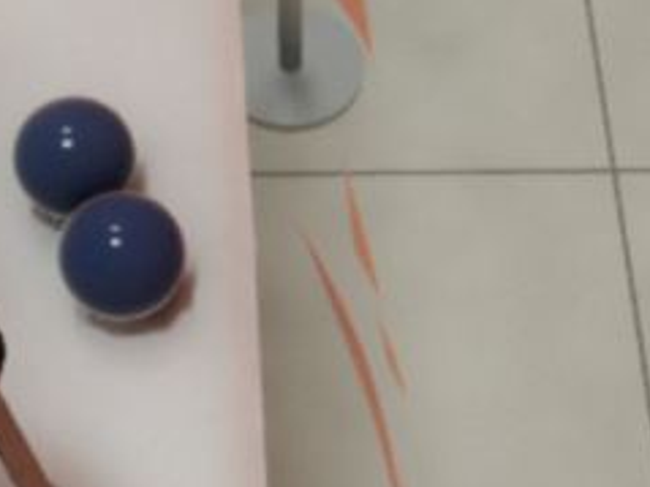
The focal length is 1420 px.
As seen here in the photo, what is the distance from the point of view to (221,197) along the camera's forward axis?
408 millimetres

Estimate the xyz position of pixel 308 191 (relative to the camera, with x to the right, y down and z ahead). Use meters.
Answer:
(-0.015, -0.046, 1.272)

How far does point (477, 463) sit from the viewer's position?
1.153 m

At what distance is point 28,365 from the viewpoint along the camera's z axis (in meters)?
0.381

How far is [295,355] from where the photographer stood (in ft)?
3.919

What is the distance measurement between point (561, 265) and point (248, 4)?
39.8 cm

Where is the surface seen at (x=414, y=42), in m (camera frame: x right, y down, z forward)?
(0.086, -0.193, 1.355)

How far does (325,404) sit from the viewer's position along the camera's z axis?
1174 millimetres

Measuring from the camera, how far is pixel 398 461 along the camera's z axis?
1152mm

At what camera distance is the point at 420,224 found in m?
1.258

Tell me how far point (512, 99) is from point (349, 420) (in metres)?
0.355

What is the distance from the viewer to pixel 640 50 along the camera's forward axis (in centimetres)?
135.6
